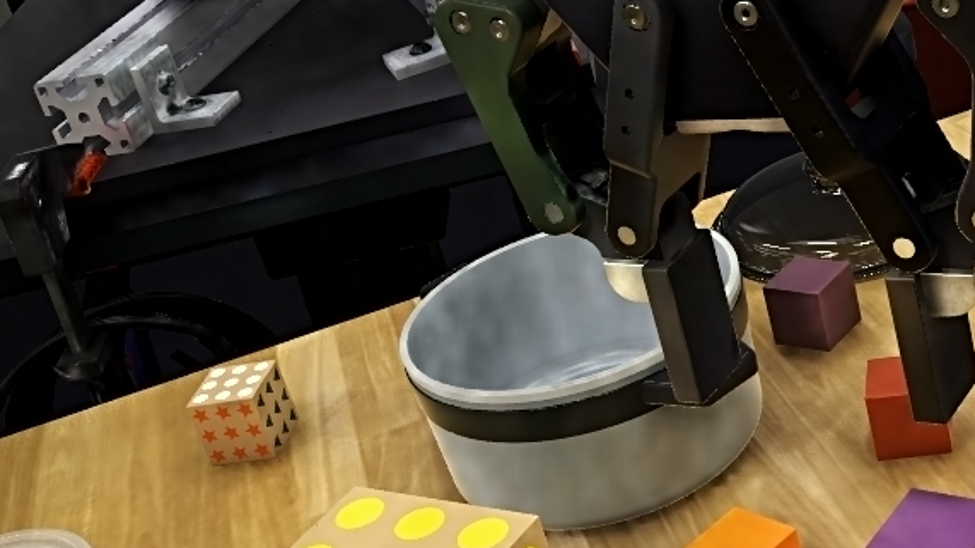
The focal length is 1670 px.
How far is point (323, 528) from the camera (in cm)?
48.5
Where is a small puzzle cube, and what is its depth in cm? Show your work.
Location: (251, 424)
Edge pixels: (191, 421), (293, 406)
Size in pixels = √((293 - 191)² + (421 - 406)²) = 103 px
True size ≈ 4.2 cm
Depth = focal length × true size / size in pixels = 1670 × 4.2 / 103 = 68.1 cm
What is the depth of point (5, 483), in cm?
71.1
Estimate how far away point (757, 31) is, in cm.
32.3
